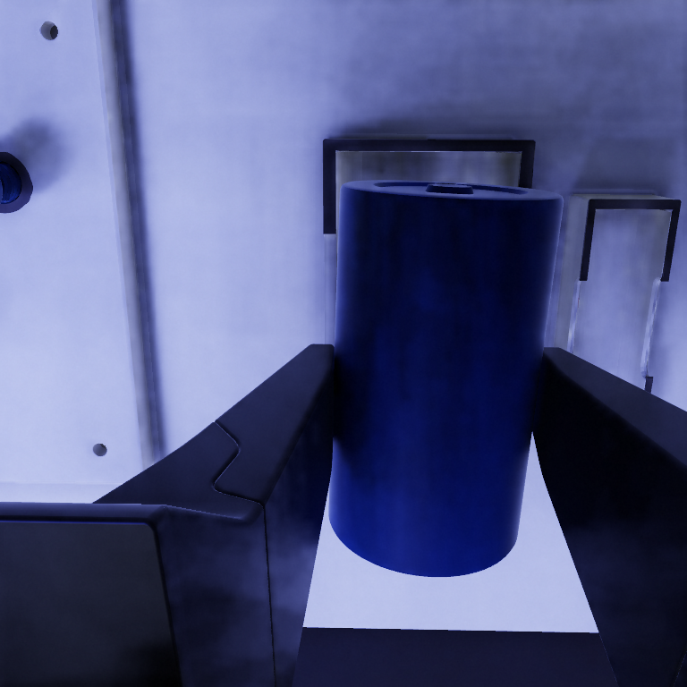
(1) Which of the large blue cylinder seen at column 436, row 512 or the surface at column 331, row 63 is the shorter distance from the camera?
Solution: the large blue cylinder seen at column 436, row 512
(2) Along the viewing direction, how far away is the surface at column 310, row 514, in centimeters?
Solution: about 8.4cm
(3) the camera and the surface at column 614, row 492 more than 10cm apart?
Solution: no
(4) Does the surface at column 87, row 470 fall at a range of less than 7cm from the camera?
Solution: no
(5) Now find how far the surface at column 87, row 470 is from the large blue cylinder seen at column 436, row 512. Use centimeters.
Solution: about 9.6cm
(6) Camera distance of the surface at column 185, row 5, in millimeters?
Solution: about 131mm
